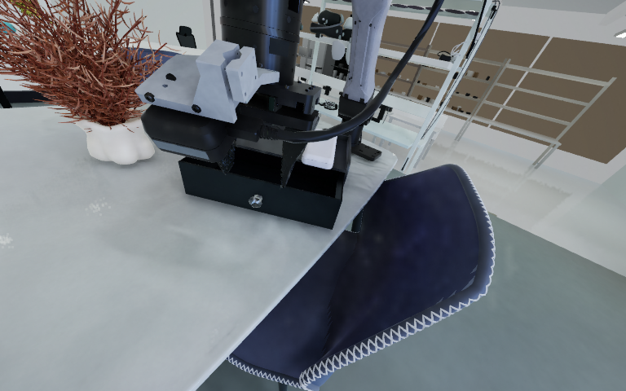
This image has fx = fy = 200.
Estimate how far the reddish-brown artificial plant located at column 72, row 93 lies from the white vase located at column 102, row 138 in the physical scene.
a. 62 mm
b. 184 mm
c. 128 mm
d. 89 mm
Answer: a
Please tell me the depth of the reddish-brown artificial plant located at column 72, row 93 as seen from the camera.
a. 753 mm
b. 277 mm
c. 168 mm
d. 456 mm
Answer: b
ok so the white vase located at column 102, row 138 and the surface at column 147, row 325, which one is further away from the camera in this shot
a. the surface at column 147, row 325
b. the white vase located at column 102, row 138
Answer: b
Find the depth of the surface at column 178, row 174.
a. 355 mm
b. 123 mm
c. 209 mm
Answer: a
